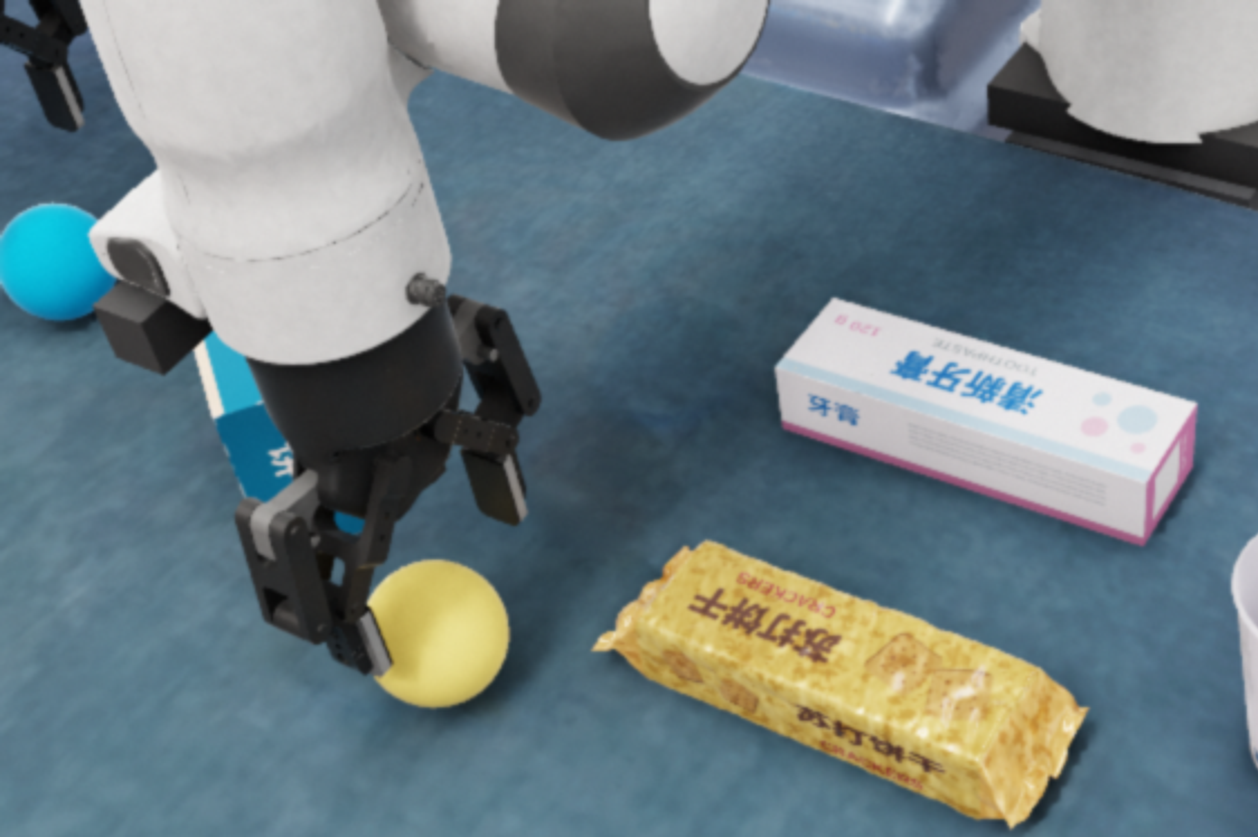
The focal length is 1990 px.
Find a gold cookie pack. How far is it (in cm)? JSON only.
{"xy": [909, 721], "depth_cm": 76.6}
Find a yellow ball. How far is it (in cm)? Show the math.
Pixel: (455, 623)
Edge pixels: (432, 559), (446, 706)
Size in the image = sqrt((446 - 432)**2 + (706 - 559)**2) = 148 px
True size ~ 6.1 cm
Depth = focal length * true size / size in the image = 1990 * 6.1 / 148 = 82.0 cm
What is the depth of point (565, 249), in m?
1.07
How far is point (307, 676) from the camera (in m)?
0.87
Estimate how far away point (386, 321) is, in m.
0.67
